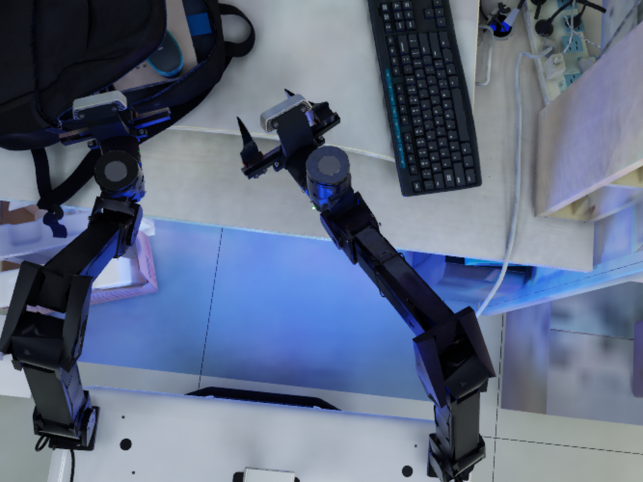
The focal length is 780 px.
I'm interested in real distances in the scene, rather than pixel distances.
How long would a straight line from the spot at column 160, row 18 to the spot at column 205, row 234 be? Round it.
About 1.0 m.

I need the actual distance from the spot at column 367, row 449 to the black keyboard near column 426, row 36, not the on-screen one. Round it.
About 0.7 m.

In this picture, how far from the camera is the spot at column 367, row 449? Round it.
About 1.3 m.

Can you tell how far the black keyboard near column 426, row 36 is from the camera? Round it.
About 1.4 m.

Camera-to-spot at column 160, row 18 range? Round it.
About 1.2 m.

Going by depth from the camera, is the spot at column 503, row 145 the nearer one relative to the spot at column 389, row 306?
Yes.

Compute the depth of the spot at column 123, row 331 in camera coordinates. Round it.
About 2.1 m.

